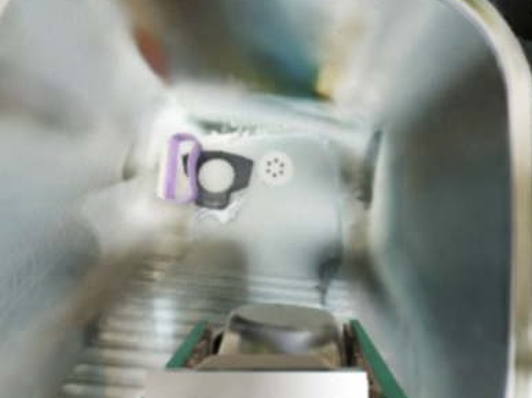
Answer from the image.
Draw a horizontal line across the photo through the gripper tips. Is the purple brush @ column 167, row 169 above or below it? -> above
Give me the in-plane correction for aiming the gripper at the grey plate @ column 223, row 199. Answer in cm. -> left by 8.5, up by 5.1
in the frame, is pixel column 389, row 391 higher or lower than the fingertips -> lower
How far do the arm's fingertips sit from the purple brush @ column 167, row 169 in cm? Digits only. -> 31.7
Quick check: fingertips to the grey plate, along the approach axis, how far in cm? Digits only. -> 26.2
